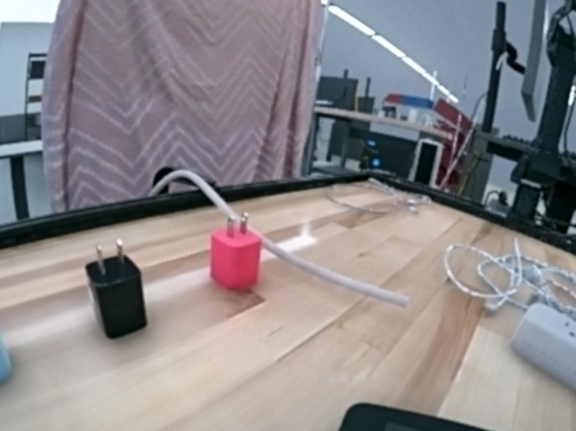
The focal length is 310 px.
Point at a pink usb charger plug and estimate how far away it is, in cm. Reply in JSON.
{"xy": [236, 247], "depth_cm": 21.2}
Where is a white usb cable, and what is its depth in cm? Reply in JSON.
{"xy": [489, 309], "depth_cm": 23.2}
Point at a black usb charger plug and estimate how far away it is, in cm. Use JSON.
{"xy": [121, 278], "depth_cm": 15.0}
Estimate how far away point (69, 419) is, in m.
0.10
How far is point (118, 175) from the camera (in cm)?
75.5
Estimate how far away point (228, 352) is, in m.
0.17
